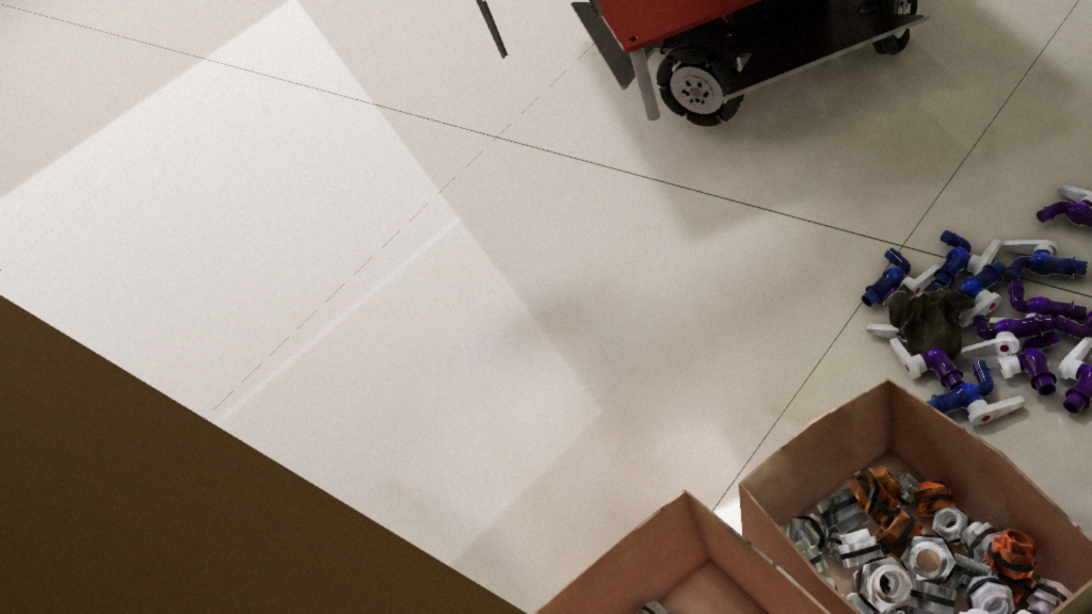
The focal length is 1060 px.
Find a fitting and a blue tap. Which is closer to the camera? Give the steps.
Fitting: at (878, 497), depth ≈ 108.5 cm
Blue tap: at (980, 283), depth ≈ 130.2 cm
Compare the depths: 108.5 < 130.2
Closer to the camera: fitting
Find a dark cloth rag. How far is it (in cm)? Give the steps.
Pixel: (924, 321)
Edges: (883, 306), (959, 329)
Apparent span = √((959 - 883)² + (329 - 306)²) = 79 px
True span ≈ 9.7 cm
Depth = focal length · true span / apparent span = 1060 · 9.7 / 79 = 130.2 cm
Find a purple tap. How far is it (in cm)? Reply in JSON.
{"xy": [1073, 210], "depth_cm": 134.1}
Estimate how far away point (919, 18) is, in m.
1.537
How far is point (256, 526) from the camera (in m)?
0.419
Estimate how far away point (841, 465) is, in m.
1.168
